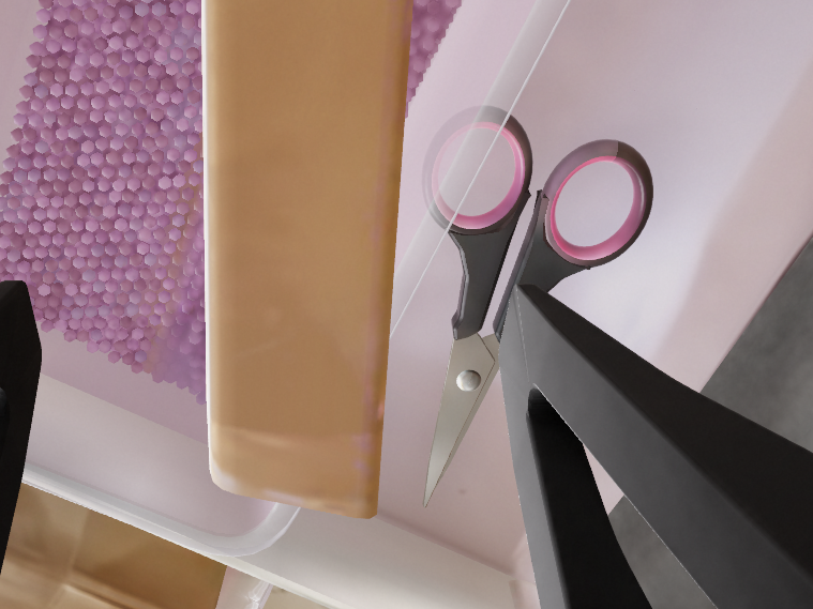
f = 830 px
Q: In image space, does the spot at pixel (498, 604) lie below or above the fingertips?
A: Below.
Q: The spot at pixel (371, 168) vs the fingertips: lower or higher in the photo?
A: Higher.
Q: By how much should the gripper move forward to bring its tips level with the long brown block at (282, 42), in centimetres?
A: 3.8 cm.
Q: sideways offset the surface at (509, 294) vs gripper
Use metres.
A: Right: 0.059 m.
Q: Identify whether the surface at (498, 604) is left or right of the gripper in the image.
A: Right.
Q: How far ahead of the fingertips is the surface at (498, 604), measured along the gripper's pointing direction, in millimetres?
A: 43 mm.
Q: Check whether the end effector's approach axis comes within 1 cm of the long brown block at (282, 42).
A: No.
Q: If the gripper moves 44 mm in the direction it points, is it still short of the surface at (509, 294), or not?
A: Yes.
